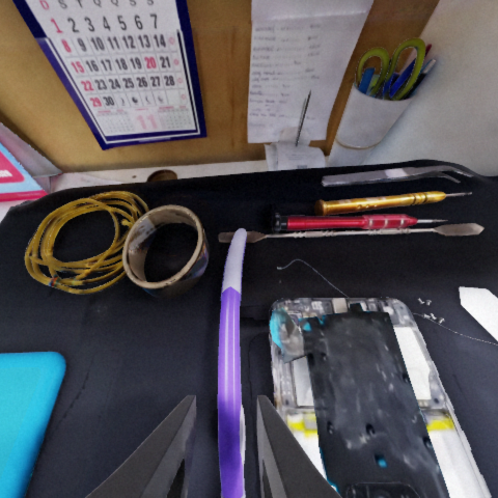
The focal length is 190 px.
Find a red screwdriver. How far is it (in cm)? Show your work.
Location: (297, 223)
Endpoints: (270, 223), (426, 223)
Size in the image = 426 - 270 = 156 px
Actual size ≈ 10.1 cm
Distance from the camera = focal length · actual size / size in the image = 190 · 10.1 / 156 = 12.3 cm
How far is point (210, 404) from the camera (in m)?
0.083
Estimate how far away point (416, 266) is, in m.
0.113
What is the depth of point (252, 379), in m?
0.087
